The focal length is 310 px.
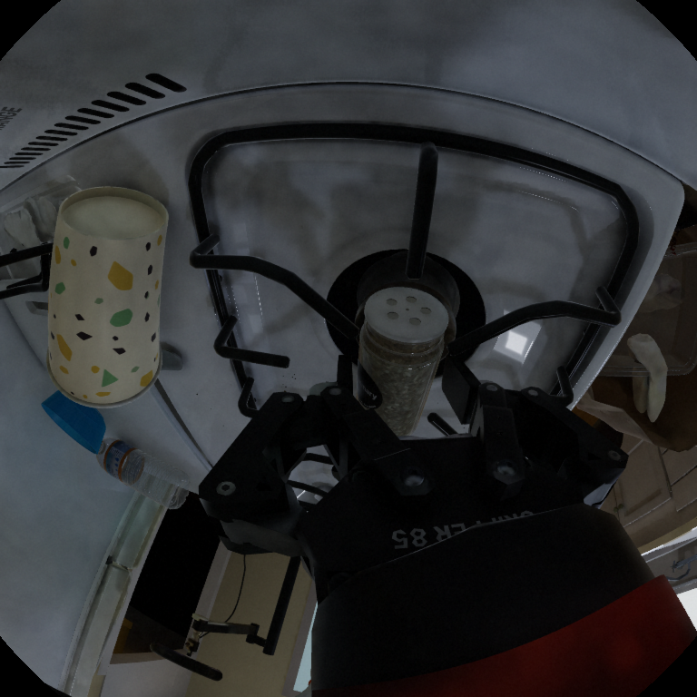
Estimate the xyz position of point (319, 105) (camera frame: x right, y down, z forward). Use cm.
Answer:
(-1.1, -9.8, 9.8)

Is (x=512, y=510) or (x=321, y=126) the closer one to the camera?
(x=512, y=510)

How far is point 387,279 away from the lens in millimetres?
178

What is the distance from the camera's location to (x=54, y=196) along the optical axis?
15.6cm

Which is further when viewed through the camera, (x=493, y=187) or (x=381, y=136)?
(x=493, y=187)

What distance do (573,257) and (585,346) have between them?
2.04 inches

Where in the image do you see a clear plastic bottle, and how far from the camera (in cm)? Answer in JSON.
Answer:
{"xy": [157, 479], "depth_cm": 36.5}

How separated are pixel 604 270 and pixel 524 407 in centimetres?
9.4

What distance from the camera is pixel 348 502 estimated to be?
0.241ft

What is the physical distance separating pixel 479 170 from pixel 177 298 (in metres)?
0.192

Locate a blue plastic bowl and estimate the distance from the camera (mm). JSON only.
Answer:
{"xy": [90, 428], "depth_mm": 320}

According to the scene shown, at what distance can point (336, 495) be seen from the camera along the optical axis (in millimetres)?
76

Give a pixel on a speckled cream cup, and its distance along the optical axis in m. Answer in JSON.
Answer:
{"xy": [97, 359], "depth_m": 0.131}

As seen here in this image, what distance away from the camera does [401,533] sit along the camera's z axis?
0.063 meters

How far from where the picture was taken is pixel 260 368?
0.238 metres

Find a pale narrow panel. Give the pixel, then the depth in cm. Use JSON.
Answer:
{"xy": [121, 575], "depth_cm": 43.2}

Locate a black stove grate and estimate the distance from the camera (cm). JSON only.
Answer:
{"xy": [10, 289], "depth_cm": 13.6}

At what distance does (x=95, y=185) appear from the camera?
0.133 metres

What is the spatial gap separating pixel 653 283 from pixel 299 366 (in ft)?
1.435

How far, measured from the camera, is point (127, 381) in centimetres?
15.5

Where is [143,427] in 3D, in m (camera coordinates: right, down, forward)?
(-0.260, 0.100, 0.328)
